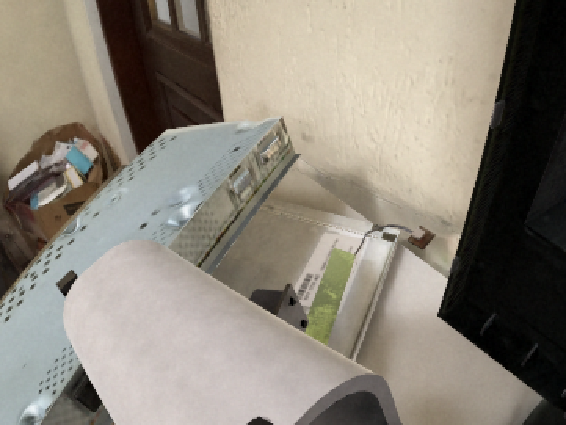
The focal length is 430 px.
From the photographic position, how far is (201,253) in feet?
0.845

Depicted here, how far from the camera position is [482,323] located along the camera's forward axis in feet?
0.681

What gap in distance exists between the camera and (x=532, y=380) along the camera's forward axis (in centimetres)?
17.9

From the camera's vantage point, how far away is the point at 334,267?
0.949 feet

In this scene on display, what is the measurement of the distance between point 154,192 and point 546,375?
269 millimetres

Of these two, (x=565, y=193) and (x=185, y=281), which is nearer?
(x=185, y=281)

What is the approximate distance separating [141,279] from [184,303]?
19mm

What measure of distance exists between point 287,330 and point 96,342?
0.048 m

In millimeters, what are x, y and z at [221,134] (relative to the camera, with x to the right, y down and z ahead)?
(-49, -61, 334)

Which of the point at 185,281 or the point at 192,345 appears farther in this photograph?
the point at 185,281

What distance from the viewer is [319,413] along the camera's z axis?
65mm

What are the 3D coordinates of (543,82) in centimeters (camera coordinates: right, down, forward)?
(8.9, -4.8, 12.7)

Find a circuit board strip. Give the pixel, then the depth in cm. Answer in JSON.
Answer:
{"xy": [336, 284], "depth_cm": 27.8}

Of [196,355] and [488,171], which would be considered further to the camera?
[488,171]

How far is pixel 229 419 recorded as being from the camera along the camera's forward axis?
0.214ft

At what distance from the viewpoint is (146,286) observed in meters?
0.103

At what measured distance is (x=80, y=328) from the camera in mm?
104

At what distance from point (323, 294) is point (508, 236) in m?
0.131
